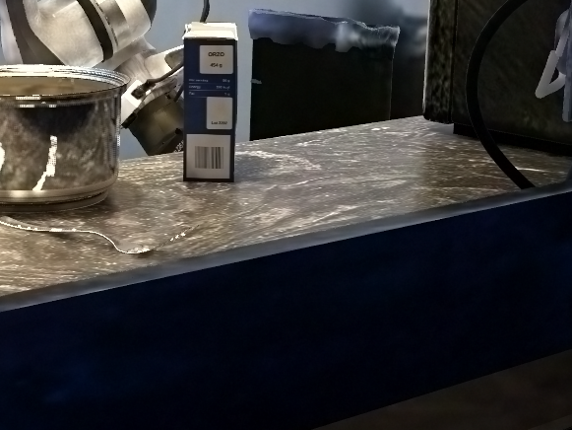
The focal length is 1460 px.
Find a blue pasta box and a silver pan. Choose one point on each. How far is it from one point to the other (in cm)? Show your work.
Blue pasta box: pixel (217, 100), depth ≈ 128.1 cm
Silver pan: pixel (20, 161), depth ≈ 116.6 cm
Difference in the image plane ≈ 17.8 cm
Depth difference = 128.1 - 116.6 = 11.5 cm
Straight-line distance = √(difference in the image plane² + depth difference²) = √(17.8² + 11.5²) = 21.2 cm
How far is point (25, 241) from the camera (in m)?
1.102
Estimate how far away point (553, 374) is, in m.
0.929
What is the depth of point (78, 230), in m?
1.102
